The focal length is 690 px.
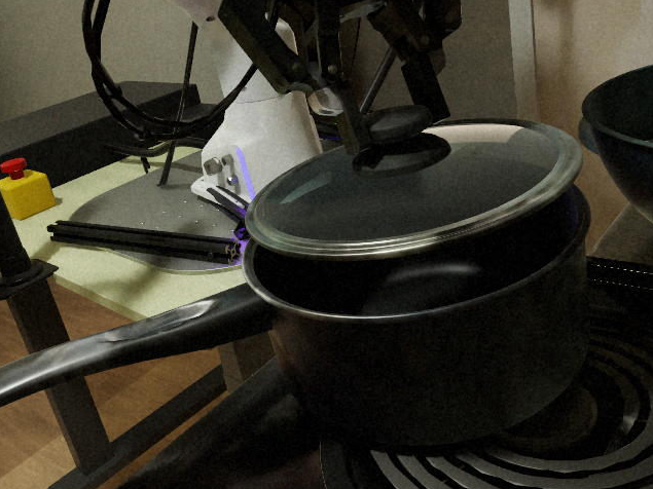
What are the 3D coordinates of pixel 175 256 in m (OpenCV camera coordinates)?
(-0.190, 0.015, 0.862)

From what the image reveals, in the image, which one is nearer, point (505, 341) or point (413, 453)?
point (505, 341)

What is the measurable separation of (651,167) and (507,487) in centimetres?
26.9

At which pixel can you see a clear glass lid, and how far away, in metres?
(326, 192), 0.374 metres

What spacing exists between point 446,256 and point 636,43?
950 millimetres

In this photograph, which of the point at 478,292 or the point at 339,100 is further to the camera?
the point at 478,292

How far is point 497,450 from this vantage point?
0.345 meters

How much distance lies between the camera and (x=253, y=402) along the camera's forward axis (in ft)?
1.398

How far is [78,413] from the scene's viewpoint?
5.248ft

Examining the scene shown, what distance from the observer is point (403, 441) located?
1.145 feet

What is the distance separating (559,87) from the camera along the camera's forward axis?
4.470 ft

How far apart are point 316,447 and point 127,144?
1.066 metres

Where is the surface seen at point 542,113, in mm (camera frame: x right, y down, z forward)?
(440, -268, 1409)

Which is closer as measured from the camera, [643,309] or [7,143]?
[643,309]

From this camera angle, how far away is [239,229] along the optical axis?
896mm

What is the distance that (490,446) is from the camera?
34.9 cm

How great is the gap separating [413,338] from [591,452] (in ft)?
0.472

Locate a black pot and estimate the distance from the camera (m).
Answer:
(493,352), 0.325 m

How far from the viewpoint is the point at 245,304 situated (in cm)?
35.6
